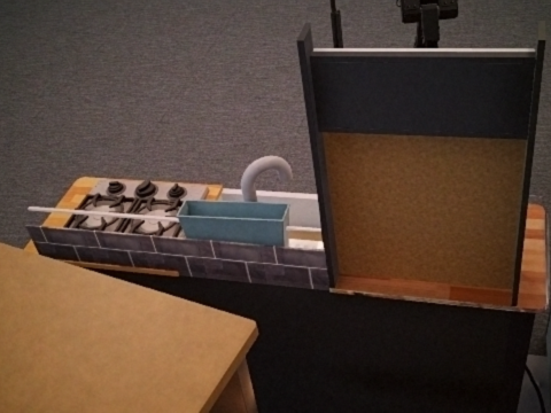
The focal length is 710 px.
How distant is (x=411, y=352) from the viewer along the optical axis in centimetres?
144.0

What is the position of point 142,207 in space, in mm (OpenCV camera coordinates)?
(-297, 1, 1602)

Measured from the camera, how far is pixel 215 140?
2.781 m

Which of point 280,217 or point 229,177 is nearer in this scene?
point 280,217

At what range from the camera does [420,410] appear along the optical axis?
155.6 cm

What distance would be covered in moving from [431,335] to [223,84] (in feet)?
6.457

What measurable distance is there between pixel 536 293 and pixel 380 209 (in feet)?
1.061

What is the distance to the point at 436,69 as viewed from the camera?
1024 mm

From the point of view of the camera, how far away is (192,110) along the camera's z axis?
2.980 metres

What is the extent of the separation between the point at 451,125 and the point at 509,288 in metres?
0.385

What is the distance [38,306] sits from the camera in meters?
1.160

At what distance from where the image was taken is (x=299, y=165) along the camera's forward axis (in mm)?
2576

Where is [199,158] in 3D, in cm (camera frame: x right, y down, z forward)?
(-28.8, -18.0, 269.9)

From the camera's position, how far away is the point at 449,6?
1.306 metres

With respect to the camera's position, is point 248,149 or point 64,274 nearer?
point 64,274

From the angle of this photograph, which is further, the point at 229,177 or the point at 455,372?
the point at 229,177

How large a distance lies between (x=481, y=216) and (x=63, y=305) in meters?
0.707

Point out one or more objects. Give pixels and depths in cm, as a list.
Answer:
- teal bin (214, 218): 134.3 cm
- tap spout (254, 173): 133.3 cm
